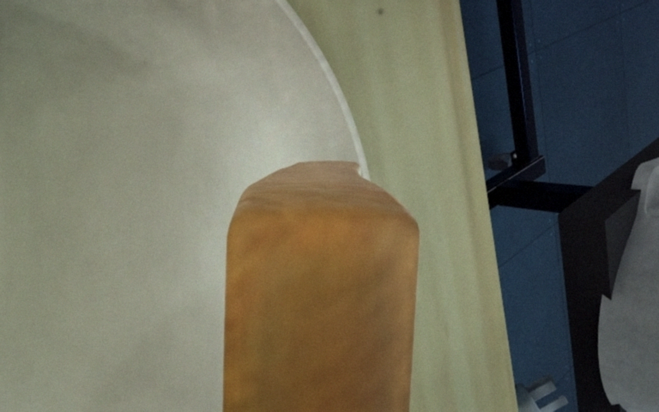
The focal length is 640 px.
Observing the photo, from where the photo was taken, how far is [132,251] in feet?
0.608

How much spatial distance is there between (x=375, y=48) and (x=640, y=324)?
0.731 ft

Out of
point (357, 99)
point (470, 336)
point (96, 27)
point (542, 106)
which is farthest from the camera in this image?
point (542, 106)

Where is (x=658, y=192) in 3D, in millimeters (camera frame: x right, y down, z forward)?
(195, -8, 377)

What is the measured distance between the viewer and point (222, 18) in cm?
18.6

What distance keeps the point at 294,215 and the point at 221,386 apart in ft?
0.556

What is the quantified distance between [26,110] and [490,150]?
1.453m

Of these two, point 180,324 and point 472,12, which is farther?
point 472,12

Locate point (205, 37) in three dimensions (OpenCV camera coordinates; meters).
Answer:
(-0.036, -0.050, 0.188)

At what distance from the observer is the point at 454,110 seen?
0.939 ft

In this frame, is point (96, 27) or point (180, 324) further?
point (180, 324)

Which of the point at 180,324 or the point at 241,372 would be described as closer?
the point at 241,372

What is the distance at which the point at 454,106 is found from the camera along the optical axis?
11.26 inches

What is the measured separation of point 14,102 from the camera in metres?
0.160

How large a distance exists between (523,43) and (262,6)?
1.262 m

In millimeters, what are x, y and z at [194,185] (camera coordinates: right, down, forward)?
(-42, -6, 197)

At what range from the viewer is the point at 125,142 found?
0.180 meters

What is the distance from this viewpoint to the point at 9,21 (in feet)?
0.515

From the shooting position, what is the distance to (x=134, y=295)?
0.614 ft

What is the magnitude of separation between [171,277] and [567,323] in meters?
1.889

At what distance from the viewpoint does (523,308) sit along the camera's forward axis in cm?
171.8

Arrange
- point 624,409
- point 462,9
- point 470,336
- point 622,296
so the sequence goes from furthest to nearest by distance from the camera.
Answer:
point 462,9
point 624,409
point 622,296
point 470,336
